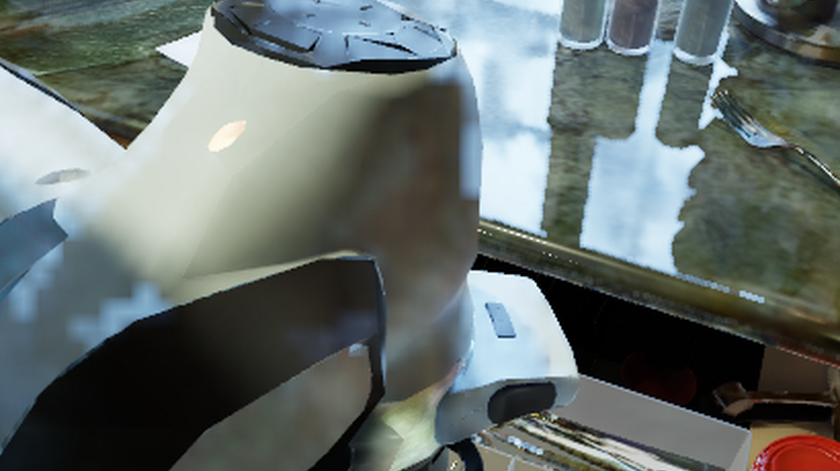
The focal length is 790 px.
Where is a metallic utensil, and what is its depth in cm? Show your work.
Location: (730, 410)
Edges: (707, 402), (837, 402)
Size in the image = 837 − 707 = 130 px
Real size ≈ 10.0 cm
Depth = focal length × real size / size in the image = 790 × 10.0 / 130 = 60.8 cm
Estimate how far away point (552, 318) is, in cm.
35.4
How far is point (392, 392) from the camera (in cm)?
27.9
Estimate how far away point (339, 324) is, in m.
0.209
